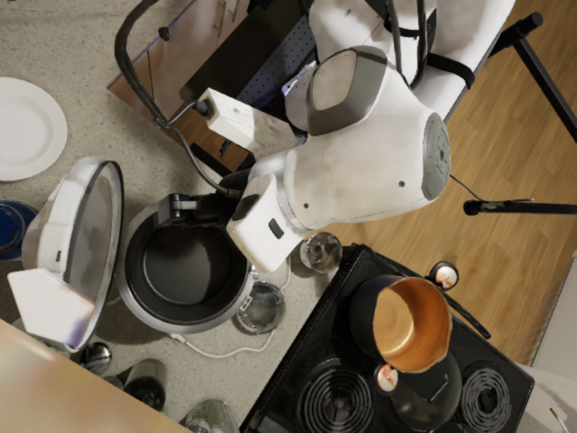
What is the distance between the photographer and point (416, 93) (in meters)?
0.424

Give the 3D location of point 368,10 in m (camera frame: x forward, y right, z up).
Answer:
(0.671, 0.153, 0.394)

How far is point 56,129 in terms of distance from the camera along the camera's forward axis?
2.623 ft

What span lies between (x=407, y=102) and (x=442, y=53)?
17.5 centimetres

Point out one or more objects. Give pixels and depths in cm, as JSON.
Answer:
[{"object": "pot", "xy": [407, 319], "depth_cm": 100.0}, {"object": "small metal bowl", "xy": [325, 255], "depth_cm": 99.5}]

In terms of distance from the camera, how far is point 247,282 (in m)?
0.714

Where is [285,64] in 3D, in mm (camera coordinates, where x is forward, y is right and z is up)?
(1069, -10, 463)

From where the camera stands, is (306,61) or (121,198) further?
(306,61)

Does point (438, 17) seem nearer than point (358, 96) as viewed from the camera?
No

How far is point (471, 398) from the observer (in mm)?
1045

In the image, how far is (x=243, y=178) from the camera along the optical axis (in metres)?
0.370

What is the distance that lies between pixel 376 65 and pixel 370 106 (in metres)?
0.044

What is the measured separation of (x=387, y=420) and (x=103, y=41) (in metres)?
1.244

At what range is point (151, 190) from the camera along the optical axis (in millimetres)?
873

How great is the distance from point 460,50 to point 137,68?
2.990 ft

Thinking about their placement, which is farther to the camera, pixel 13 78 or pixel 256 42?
pixel 256 42

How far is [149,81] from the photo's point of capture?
115.3 cm

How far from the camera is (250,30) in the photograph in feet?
3.477
